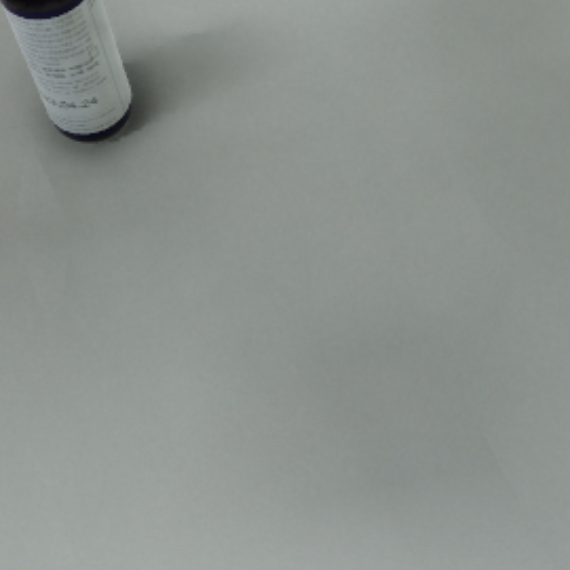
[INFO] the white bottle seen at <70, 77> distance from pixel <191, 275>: 6 cm
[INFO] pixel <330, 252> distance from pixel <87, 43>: 8 cm
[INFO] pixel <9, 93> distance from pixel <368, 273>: 12 cm
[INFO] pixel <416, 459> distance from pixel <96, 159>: 13 cm
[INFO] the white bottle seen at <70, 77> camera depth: 34 cm
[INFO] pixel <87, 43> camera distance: 33 cm
